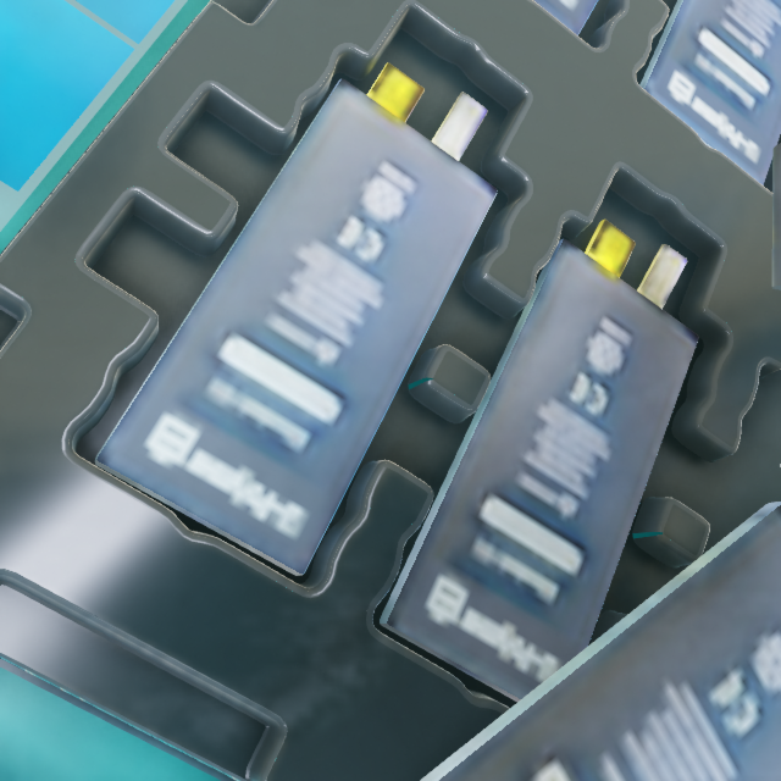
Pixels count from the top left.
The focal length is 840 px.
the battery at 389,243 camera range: 17.7 centimeters
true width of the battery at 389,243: 4.3 centimeters
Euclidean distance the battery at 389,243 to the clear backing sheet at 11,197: 7.6 centimeters
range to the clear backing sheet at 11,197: 16.6 centimeters
